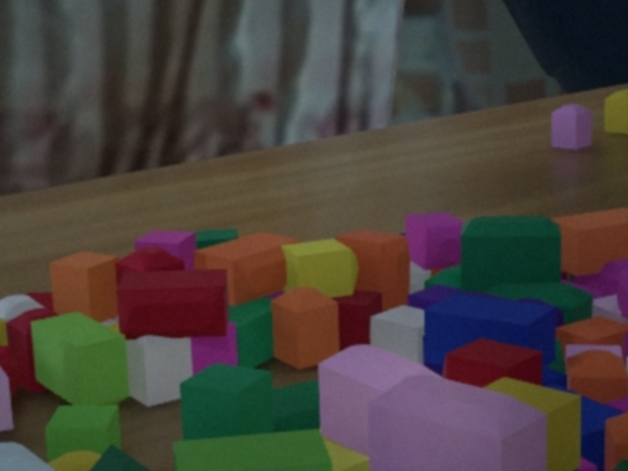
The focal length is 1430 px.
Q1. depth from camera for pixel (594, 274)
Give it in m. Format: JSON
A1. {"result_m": 0.244}

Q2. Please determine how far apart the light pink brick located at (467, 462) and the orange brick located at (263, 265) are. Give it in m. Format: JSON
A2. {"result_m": 0.105}

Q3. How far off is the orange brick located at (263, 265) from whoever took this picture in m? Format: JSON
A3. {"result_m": 0.239}

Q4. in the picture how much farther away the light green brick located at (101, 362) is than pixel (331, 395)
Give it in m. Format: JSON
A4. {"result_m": 0.033}

